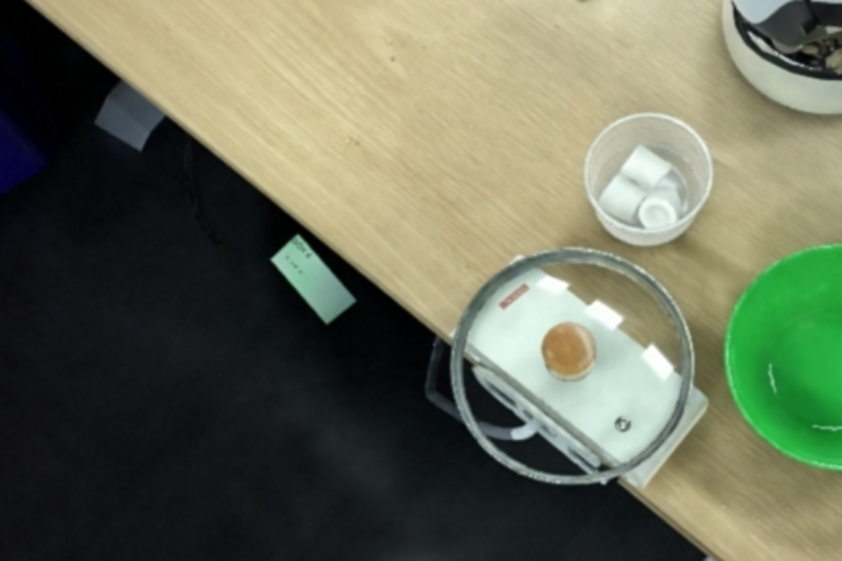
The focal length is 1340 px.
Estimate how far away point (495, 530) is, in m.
1.717
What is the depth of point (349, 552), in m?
1.735
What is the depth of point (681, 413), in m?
0.910
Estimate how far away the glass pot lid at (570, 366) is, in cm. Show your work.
Actual size ≈ 16.8 cm
Opposite edges: (449, 366), (693, 366)
Apparent size = 693 - 449 = 244 px
Depth = focal length * actual size / apparent size = 1340 * 16.8 / 244 = 92.3 cm
